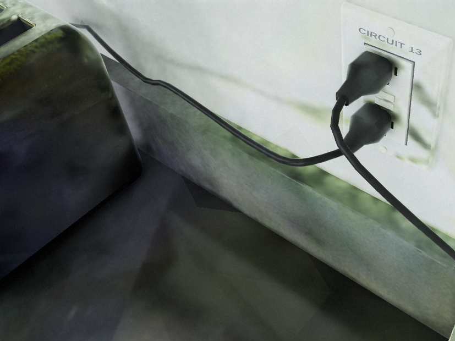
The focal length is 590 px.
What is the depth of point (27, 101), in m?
0.48
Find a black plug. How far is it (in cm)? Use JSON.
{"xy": [365, 124], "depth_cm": 36.9}
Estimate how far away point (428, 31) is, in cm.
32.4
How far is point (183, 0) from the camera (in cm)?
46.0
